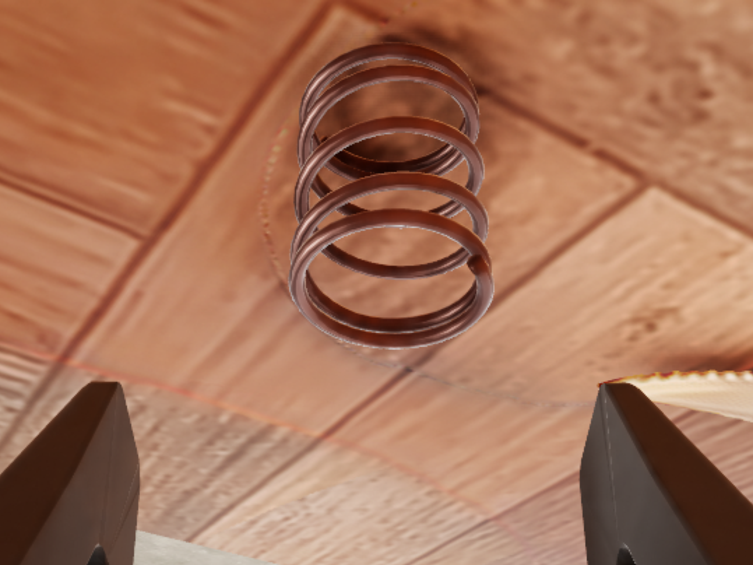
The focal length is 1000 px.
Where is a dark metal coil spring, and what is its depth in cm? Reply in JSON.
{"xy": [460, 90], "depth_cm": 11.4}
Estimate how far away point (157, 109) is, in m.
0.124
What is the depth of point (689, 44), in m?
0.115
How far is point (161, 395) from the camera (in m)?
0.180
